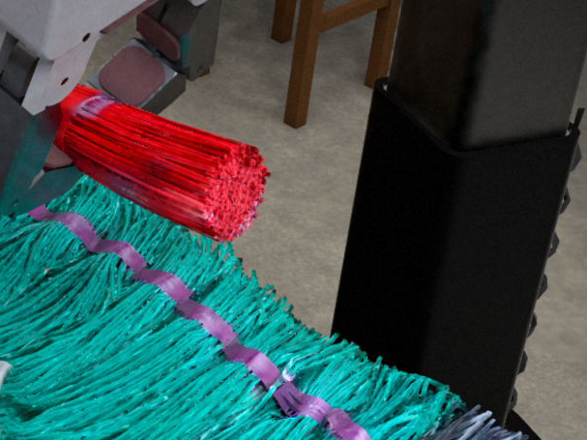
Q: Is the distance from the camera to the wooden stool at pixel [305, 54] smaller than the distance from the camera to the point at [430, 58]? (yes/no)
A: no
Q: Out of the point at [92, 387] and the point at [402, 295], which is closer in?
A: the point at [92, 387]
Q: Find the distance between the point at [154, 265] and the camera.
A: 0.96 m
Q: dist the point at [92, 387] to the point at [430, 58]?
A: 0.57 m
Q: How far are the point at [154, 265] and the wooden stool at pixel [305, 54] from each other?
A: 1.91 m
Q: The point at [510, 296] is it farther from camera than the point at [350, 167]? (yes/no)
A: no
